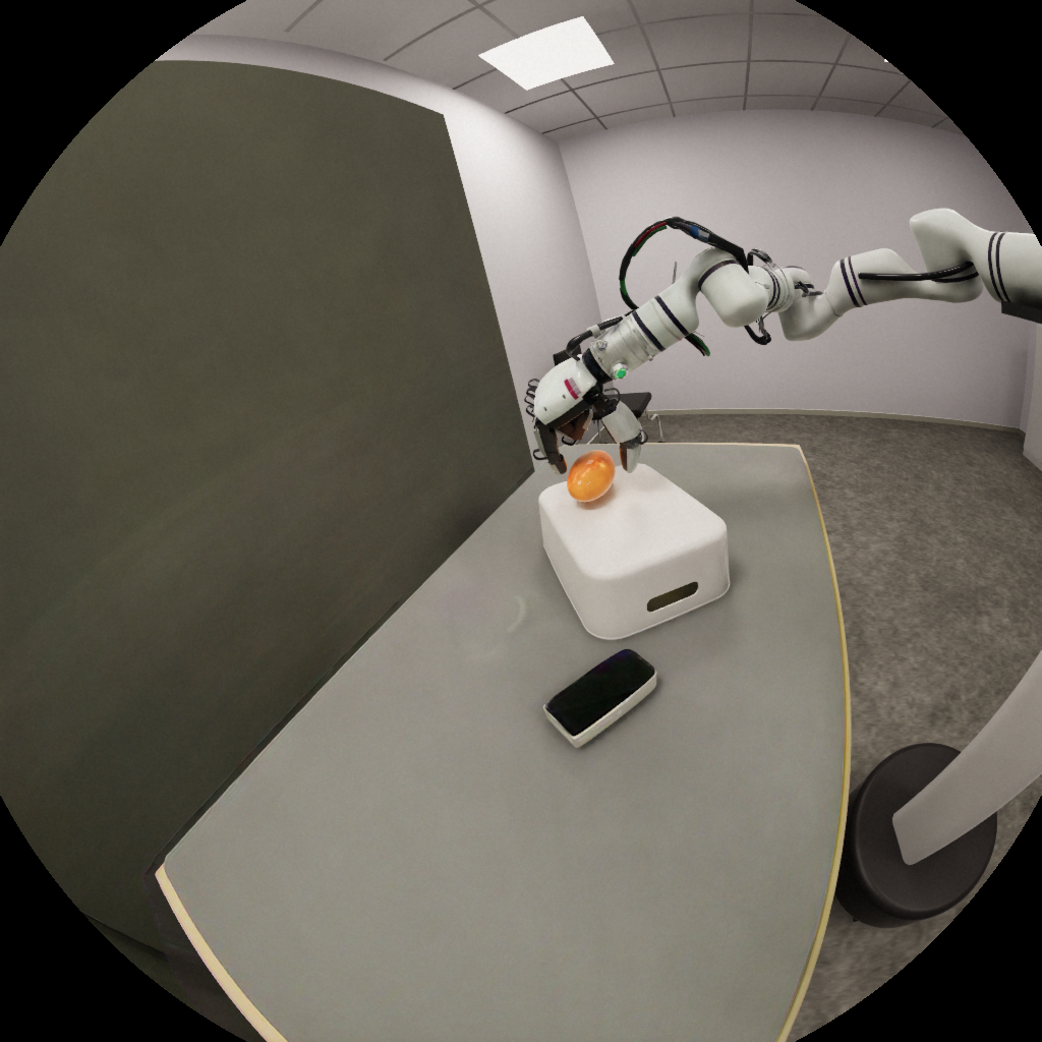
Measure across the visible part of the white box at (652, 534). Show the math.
Real size ~ 21.8 cm
Opposite edges: (557, 575), (710, 510)
Size in pixels = sqrt((710 - 557)**2 + (575 - 510)**2) = 166 px
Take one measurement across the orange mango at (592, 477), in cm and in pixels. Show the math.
Real size ~ 6.1 cm
Opposite edges: (575, 461), (606, 491)
Size in pixels = sqrt((606 - 575)**2 + (491 - 461)**2) = 43 px
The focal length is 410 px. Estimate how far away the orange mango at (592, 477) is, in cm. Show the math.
Depth = focal length * real size / size in pixels = 410 * 6.1 / 43 = 58.2 cm
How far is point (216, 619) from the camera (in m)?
0.448
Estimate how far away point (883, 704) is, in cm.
80.9
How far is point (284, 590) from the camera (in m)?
0.554
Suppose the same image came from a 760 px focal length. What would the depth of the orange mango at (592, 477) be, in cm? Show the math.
Depth = focal length * real size / size in pixels = 760 * 6.1 / 43 = 107.8 cm
